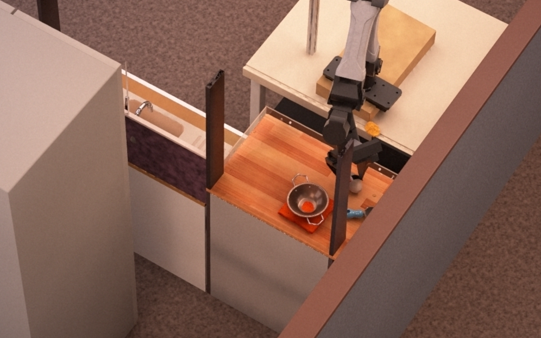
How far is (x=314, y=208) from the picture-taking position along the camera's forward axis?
4.49 m

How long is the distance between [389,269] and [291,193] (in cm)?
30.6

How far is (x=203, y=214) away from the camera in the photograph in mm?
4634

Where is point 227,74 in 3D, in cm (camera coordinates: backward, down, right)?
(-535.1, -27.0, -12.2)

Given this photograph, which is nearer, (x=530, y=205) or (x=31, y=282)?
(x=31, y=282)

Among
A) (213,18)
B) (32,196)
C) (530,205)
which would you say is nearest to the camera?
(32,196)

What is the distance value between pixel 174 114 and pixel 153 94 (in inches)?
3.21

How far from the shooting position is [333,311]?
4.09 meters

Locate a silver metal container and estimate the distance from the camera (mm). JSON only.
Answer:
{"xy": [306, 192], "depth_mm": 4508}

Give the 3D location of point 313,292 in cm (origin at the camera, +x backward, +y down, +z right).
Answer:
(-411.7, 27.1, 9.4)

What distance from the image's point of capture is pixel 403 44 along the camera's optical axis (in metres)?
4.78

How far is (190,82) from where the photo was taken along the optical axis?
5.33 meters

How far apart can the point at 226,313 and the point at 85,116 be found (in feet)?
3.67

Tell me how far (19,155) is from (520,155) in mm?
1795

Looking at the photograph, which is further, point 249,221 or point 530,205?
point 530,205

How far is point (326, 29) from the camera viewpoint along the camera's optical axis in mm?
4871

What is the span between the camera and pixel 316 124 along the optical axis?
5.13m

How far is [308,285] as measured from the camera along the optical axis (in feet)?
15.06
